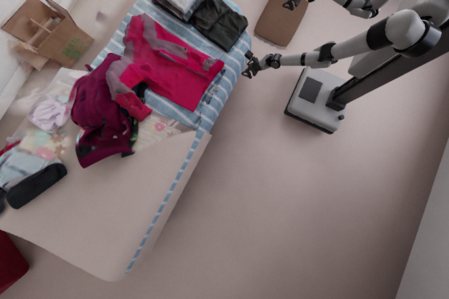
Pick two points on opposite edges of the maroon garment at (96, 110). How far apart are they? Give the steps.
Real size ≈ 29.2 cm
Edge pixels: (70, 115), (120, 106)
Size in the image = √((120 - 70)² + (115 - 106)²) = 51 px
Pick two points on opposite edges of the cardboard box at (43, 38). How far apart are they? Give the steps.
Real size ≈ 56.7 cm
Edge pixels: (24, 60), (68, 12)
Size in the image = √((68 - 24)² + (60 - 12)²) = 65 px
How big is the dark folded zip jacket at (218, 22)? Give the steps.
Real size ≈ 34.6 cm
Edge pixels: (201, 9), (239, 37)
Size in the image = √((239 - 201)² + (37 - 9)²) = 47 px
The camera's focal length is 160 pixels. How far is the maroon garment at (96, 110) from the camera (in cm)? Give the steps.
Depth = focal length · real size / size in the image = 160 · 29.2 / 51 = 91.6 cm
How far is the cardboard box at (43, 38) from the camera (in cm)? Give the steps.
Depth = focal length · real size / size in the image = 160 · 56.7 / 65 = 139.6 cm
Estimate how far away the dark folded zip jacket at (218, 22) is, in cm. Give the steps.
Depth = focal length · real size / size in the image = 160 · 34.6 / 47 = 117.8 cm
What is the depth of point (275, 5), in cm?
158.9
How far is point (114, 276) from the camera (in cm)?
93.8
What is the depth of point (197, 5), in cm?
106.4
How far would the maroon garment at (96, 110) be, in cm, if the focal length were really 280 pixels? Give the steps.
Depth = focal length · real size / size in the image = 280 · 29.2 / 51 = 160.3 cm
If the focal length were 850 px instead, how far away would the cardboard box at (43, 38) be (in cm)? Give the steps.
Depth = focal length · real size / size in the image = 850 · 56.7 / 65 = 741.5 cm
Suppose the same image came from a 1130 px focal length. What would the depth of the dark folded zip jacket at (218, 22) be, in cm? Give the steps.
Depth = focal length · real size / size in the image = 1130 · 34.6 / 47 = 831.9 cm
